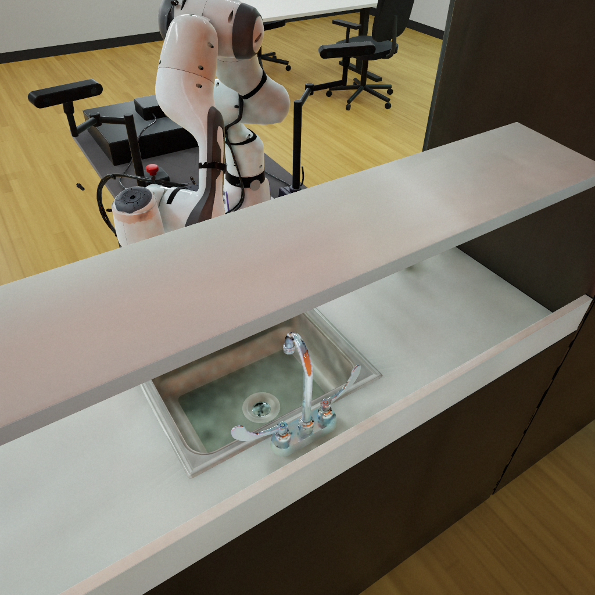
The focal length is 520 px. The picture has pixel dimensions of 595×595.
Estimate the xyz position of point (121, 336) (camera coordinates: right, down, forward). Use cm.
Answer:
(-19.6, 4.4, 57.2)

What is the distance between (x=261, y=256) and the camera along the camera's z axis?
682 millimetres

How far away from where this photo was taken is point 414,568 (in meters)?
1.69

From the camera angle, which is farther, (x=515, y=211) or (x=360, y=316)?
(x=360, y=316)

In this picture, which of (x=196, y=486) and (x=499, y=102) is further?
(x=499, y=102)

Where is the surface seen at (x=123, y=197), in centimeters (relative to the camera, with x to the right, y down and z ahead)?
(-31.6, -18.1, 93.7)

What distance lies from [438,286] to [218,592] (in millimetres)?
920

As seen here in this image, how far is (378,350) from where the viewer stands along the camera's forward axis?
124.6 centimetres

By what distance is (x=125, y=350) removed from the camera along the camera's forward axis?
1.833 ft

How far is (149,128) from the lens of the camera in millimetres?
1965

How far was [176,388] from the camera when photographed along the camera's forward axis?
128.2 centimetres

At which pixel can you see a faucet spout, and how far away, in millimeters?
[288, 344], 986 millimeters

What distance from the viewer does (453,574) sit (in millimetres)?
1675

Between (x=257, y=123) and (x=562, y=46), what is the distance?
73.6 centimetres

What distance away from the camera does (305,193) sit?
0.80 m

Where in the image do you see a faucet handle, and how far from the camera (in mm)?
(242, 432), 960 mm

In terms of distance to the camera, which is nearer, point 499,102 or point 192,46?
point 192,46

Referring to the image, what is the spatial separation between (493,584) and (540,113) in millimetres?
1427

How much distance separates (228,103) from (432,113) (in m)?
0.58
